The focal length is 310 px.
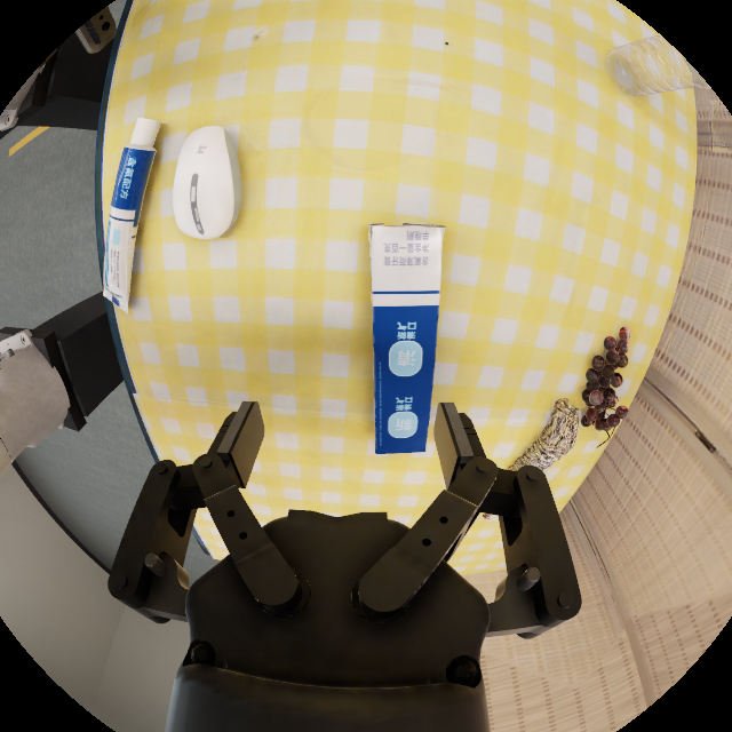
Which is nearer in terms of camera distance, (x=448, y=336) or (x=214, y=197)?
(x=214, y=197)

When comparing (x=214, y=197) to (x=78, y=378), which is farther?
(x=78, y=378)

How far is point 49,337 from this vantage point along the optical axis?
270 mm

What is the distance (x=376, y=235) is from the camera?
20.5cm

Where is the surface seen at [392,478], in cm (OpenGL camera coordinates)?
(3.6, -15.0, -38.8)

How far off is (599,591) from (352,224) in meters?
0.877

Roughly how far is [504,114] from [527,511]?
11.55 inches

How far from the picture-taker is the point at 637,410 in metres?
0.405

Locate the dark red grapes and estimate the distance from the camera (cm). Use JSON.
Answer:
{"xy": [610, 375], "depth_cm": 27.8}

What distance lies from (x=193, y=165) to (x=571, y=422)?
1.535 ft

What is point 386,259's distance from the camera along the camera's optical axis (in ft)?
0.698

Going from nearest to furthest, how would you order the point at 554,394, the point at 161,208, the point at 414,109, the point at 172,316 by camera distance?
1. the point at 414,109
2. the point at 161,208
3. the point at 172,316
4. the point at 554,394

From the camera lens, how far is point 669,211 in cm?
20.0

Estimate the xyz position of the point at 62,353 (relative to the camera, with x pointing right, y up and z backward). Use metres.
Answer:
(-0.456, 0.018, -0.297)

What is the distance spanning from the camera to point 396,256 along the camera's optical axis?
211mm

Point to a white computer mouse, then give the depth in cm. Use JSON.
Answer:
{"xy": [217, 200], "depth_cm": 20.0}

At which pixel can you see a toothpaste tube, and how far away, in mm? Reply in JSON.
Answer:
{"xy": [128, 223], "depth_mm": 201}

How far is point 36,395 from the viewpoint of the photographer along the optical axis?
249 mm

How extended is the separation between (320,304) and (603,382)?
33.6 centimetres

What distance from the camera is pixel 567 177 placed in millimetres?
206
